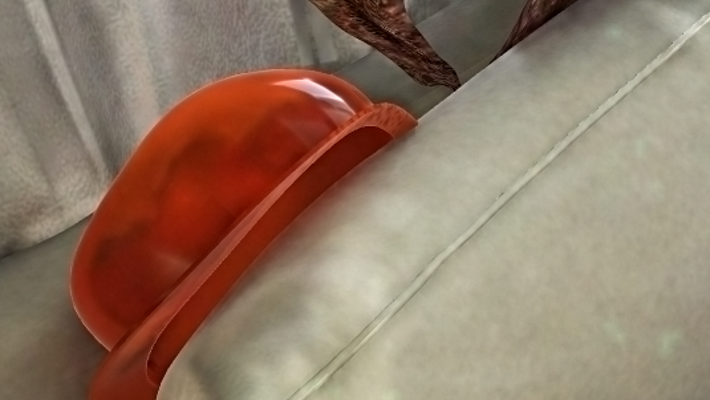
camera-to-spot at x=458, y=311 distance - 52 centimeters
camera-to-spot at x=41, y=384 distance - 62 centimeters
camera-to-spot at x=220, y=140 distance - 55 centimeters
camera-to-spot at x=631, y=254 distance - 58 centimeters
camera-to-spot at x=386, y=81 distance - 80 centimeters
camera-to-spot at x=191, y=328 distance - 66 centimeters
